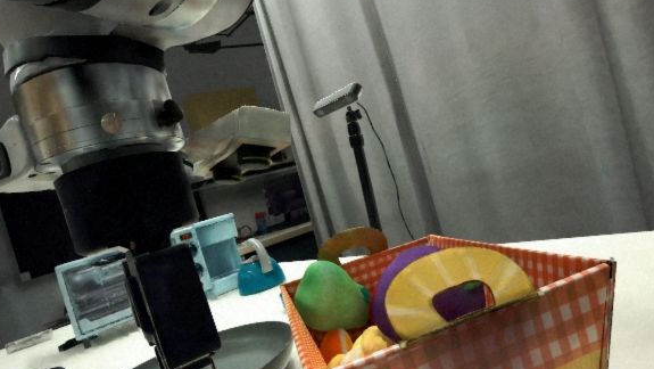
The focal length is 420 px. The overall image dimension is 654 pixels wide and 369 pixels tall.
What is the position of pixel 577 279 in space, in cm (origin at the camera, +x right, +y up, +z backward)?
(13.5, -5.1, -21.8)

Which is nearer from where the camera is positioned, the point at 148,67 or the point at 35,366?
the point at 148,67

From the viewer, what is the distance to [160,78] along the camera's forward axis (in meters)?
0.278

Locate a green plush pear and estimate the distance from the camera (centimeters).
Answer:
(339,301), 38.1 centimeters

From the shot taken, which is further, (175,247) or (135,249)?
(135,249)

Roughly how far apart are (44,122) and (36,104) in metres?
0.011

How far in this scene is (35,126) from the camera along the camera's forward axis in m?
0.240

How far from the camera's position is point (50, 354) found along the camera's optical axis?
1.061 metres

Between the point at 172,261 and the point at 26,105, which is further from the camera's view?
the point at 26,105

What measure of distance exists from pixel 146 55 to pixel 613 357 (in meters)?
0.389

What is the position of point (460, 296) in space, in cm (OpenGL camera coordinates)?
(8.7, -7.4, -26.9)

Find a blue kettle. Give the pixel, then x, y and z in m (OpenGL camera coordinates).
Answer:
(263, 273), at (-0.153, -0.218, -1.023)

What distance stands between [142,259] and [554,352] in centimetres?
22.4

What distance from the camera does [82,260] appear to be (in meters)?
0.992

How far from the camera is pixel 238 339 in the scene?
23.20 inches

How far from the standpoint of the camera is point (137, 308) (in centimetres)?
24.1

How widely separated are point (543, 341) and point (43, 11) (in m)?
0.327

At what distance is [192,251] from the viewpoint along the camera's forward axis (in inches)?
43.47

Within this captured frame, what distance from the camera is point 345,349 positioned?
375mm
